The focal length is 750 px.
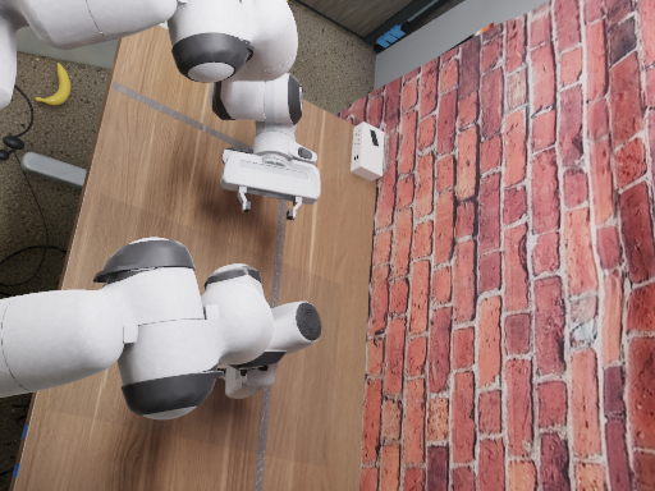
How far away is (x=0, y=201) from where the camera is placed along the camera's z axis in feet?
7.546

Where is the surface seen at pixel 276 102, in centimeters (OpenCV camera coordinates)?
(-9.8, -27.6, 144.7)

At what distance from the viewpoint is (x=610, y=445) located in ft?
4.093

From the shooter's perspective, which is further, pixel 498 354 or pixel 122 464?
pixel 498 354

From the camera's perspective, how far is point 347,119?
7.300 feet

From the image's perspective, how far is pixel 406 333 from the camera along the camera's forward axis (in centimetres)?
171.6

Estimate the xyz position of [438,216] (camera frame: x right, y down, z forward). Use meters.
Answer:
(0.262, -0.068, 1.770)

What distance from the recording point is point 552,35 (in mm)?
1683

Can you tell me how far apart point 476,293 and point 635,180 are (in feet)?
1.303

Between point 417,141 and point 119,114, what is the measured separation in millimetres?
757

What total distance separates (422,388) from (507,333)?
0.793 feet

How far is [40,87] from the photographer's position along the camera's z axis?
2.493 m

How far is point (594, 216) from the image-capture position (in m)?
1.430

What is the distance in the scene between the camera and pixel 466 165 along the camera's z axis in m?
1.746

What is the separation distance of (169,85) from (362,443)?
3.039 feet

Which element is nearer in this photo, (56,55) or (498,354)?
(498,354)

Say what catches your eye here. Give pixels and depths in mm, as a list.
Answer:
- white power outlet box [362,155]: 1940 mm
- toy banana [64,91]: 2502 mm
